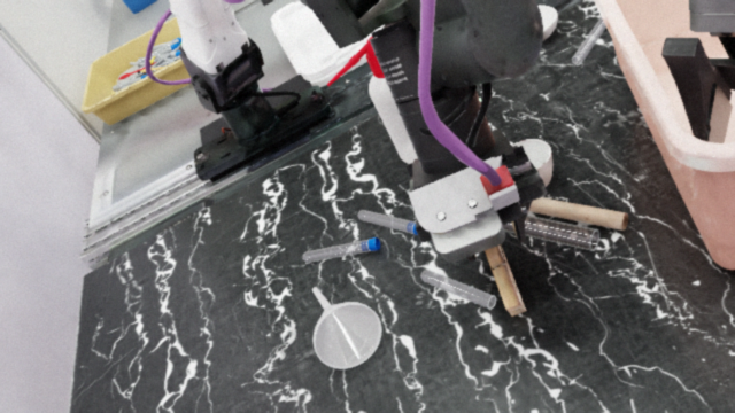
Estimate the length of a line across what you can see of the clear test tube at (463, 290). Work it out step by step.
Real size ≈ 7.3 cm
Edge pixels: (421, 274), (495, 303)
Size in pixels = √((495 - 421)² + (303 - 274)²) = 79 px
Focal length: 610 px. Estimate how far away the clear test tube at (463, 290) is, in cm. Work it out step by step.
Depth = focal length · real size / size in pixels = 610 · 7.3 / 79 = 56.4 cm
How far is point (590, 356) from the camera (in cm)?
45.1
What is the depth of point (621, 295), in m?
0.474
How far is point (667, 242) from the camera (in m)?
0.490
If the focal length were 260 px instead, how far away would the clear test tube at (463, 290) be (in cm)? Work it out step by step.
Depth = focal length · real size / size in pixels = 260 · 7.3 / 79 = 24.0 cm
